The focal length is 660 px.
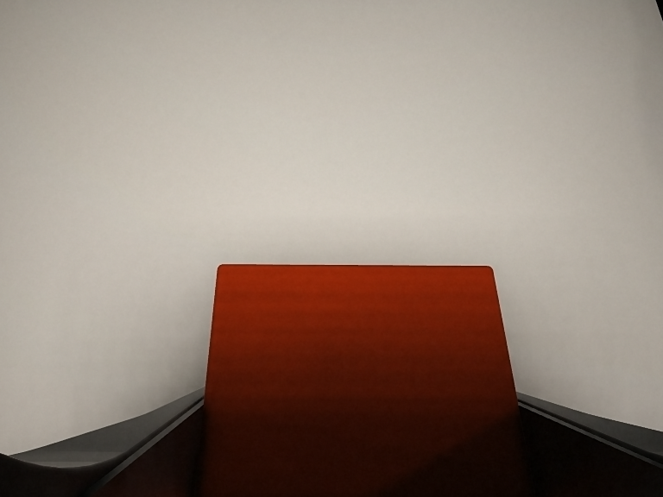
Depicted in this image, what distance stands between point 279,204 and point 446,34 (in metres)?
0.101

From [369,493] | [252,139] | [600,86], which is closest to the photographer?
[369,493]

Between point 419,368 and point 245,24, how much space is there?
181 mm

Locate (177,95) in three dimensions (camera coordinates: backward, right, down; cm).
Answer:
(-22.7, -5.3, -5.3)

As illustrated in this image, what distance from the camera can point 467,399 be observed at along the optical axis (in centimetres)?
10.6

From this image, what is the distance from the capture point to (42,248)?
19.2cm

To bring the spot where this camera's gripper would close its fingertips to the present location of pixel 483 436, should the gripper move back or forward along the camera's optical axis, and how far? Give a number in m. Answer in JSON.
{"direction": "back", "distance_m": 0.031}

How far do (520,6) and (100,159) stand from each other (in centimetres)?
17.0

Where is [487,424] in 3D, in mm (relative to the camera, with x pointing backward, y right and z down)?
(-103, 24, 27)

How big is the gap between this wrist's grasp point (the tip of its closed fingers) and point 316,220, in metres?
0.079

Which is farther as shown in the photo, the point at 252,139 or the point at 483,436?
the point at 252,139

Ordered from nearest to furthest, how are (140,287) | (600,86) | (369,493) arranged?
(369,493) → (140,287) → (600,86)

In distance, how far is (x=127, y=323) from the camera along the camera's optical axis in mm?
180

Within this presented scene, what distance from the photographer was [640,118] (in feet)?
0.763

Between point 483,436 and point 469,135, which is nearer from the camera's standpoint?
point 483,436

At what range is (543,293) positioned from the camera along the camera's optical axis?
193 millimetres

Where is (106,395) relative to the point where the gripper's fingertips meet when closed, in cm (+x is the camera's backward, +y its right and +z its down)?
(-3.6, -6.0, 0.8)

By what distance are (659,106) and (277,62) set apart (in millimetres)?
135

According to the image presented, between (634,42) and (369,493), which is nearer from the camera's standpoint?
(369,493)

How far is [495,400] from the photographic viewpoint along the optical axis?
10.6 centimetres

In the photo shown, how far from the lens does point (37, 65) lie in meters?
0.232

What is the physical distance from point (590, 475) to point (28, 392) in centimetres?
14.0

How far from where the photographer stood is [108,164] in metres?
0.210

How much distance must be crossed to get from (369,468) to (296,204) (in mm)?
117

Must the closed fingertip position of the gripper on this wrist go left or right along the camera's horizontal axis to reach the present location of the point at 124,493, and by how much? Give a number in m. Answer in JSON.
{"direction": "left", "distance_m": 0.023}

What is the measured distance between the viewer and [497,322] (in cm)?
11.4

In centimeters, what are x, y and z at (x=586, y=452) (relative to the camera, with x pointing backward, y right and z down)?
(-8.3, 3.1, 2.5)
